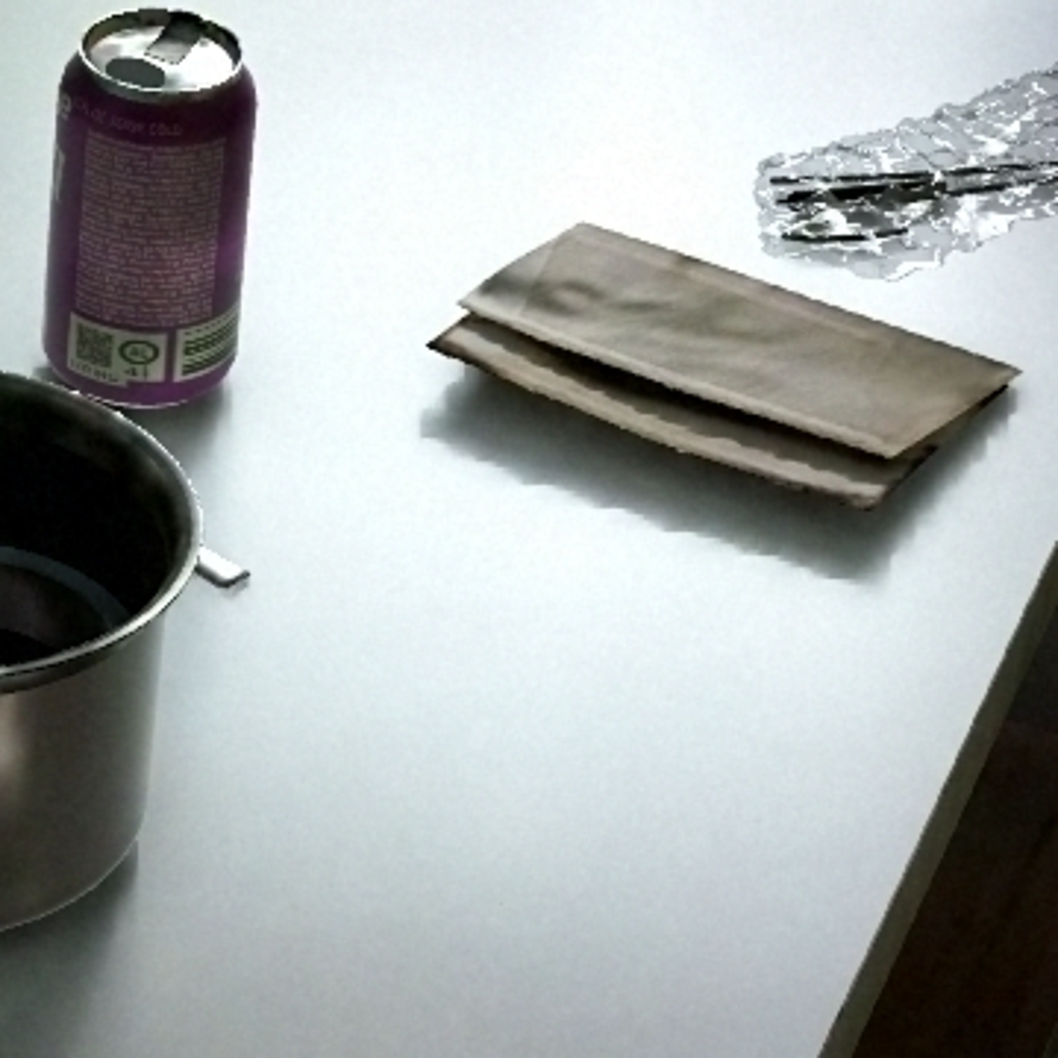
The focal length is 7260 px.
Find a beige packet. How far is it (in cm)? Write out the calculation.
Pixel: (750, 362)
Edge pixels: (482, 284), (945, 442)
Size in pixels = sqrt((945 - 482)**2 + (442 - 284)**2) = 489 px
Real size ~ 16.6 cm
Distance = focal length * real size / size in pixels = 7260 * 16.6 / 489 = 246.5 cm
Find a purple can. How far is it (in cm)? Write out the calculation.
Pixel: (151, 80)
Edge pixels: (132, 407), (165, 9)
Size in pixels = sqrt((165 - 132)**2 + (407 - 9)**2) = 399 px
Real size ~ 13.1 cm
Distance = focal length * real size / size in pixels = 7260 * 13.1 / 399 = 238.4 cm
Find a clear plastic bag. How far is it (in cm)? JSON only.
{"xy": [930, 180], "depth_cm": 254.1}
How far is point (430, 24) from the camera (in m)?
2.630
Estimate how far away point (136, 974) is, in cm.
214.5
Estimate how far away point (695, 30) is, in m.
2.638
